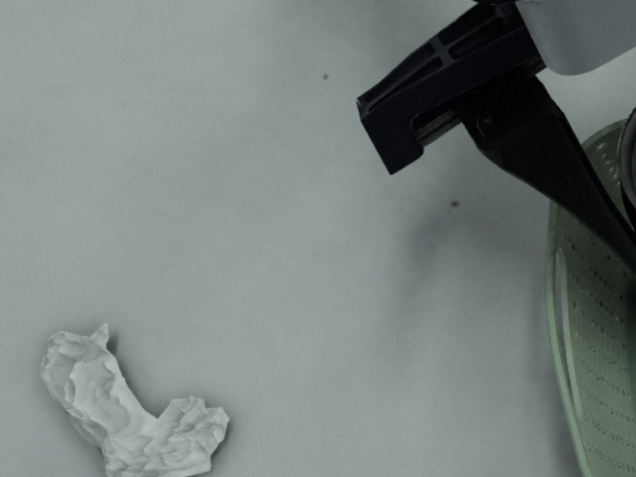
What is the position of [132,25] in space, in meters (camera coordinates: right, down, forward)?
(-0.095, -0.109, 0.640)

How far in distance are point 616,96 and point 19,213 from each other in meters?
0.295

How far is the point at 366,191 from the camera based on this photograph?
56.0 centimetres

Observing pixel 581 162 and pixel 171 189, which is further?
pixel 171 189

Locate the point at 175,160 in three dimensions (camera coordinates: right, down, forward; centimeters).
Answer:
(-6.8, -3.7, 60.2)

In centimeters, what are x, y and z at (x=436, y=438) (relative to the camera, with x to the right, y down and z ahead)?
(4.8, 8.2, 51.0)

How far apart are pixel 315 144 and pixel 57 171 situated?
0.136 m

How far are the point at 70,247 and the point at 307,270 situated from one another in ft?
0.408

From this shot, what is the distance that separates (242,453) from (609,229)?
9.75 inches

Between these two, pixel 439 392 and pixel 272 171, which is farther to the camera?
pixel 272 171

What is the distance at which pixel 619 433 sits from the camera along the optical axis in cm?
45.3

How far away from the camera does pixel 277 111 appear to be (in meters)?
0.591

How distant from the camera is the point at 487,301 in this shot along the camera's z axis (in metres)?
0.522

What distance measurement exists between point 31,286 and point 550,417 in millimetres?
259

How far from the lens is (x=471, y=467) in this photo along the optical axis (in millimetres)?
501

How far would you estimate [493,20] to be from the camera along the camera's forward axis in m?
0.327

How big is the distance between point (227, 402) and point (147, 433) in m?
0.036

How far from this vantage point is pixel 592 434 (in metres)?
0.417

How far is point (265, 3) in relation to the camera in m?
0.616

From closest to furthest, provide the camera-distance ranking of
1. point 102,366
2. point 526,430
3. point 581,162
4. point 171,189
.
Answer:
point 581,162, point 526,430, point 102,366, point 171,189

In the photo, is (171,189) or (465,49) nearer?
(465,49)

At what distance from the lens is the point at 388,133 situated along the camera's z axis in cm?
32.9

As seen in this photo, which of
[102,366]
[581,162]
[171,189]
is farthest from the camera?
[171,189]
